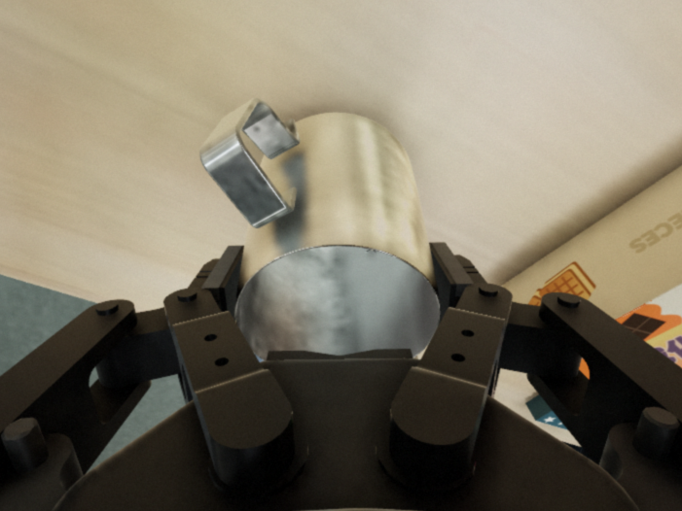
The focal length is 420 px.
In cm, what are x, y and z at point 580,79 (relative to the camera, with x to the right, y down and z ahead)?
(9.9, -7.3, 17.3)

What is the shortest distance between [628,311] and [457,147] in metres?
0.106

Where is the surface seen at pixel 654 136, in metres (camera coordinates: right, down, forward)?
(0.143, -0.054, 0.190)

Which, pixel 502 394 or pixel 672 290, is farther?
pixel 502 394

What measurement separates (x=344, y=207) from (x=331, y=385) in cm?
5.4

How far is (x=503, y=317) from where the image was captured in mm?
99

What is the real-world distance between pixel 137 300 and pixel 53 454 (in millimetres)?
199

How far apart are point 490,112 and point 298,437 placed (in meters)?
0.164

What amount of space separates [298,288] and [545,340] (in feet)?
0.330

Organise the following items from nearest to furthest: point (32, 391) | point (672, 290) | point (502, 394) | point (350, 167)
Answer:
point (32, 391), point (350, 167), point (672, 290), point (502, 394)

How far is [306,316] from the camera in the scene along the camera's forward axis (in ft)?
0.547

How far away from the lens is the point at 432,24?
0.158 m

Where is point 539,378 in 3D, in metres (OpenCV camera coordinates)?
(0.052, 0.032, 0.109)

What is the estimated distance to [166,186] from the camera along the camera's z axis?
203 mm

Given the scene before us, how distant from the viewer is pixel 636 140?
0.192 m

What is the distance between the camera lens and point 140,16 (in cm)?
15.4

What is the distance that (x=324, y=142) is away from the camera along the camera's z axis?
145 mm

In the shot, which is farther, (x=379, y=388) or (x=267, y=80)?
(x=267, y=80)

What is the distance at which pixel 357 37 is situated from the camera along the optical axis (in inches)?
6.33

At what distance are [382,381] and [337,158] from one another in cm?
8.0

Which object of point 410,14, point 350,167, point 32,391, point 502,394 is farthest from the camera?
point 502,394

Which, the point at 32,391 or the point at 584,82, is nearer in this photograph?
the point at 32,391

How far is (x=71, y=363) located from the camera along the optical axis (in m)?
0.084
